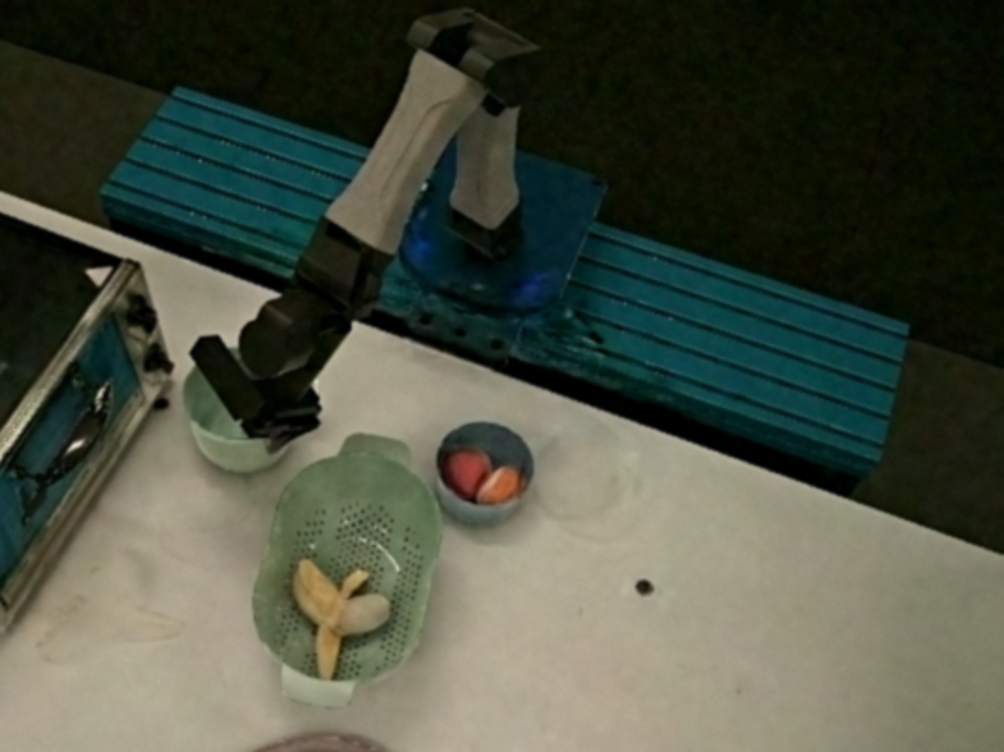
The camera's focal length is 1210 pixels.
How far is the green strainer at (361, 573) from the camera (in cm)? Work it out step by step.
Physical size ~ 17.9 cm
Opposite edges: (265, 554), (430, 587)
Size in the image = sqrt((430 - 265)**2 + (587 - 554)**2) = 168 px
Distance from the camera = focal length * physical size / size in the image = 1210 * 17.9 / 168 = 128.9 cm
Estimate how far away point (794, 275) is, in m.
2.374
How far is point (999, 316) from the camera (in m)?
2.344
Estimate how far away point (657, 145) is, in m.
2.544
